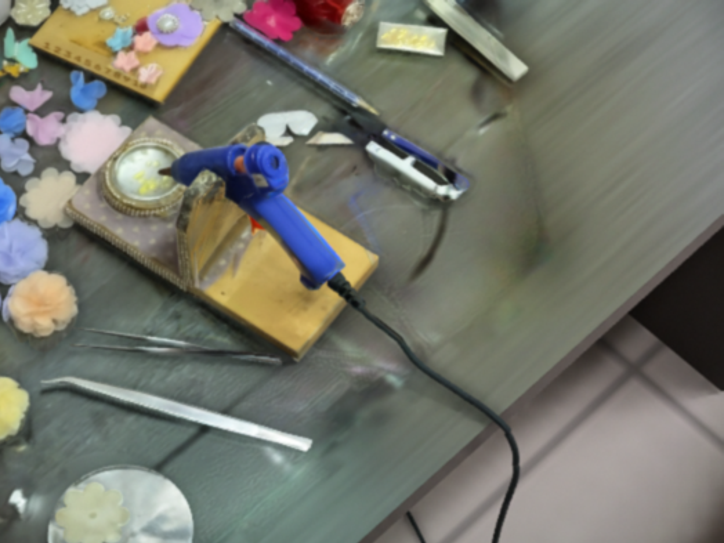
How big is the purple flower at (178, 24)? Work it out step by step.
Actual size ≈ 4.3 cm
Edges: (154, 37), (200, 14)
Size in the image = √((200 − 154)² + (37 − 14)²) = 51 px
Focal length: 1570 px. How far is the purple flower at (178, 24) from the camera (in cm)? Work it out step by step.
Distance = focal length × actual size ÷ size in the image = 1570 × 4.3 ÷ 51 = 132.4 cm
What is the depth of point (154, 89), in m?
1.234
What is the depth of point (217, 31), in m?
1.268
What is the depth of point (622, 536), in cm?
184.2
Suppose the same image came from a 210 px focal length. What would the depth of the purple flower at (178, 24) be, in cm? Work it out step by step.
Distance = focal length × actual size ÷ size in the image = 210 × 4.3 ÷ 51 = 17.7 cm
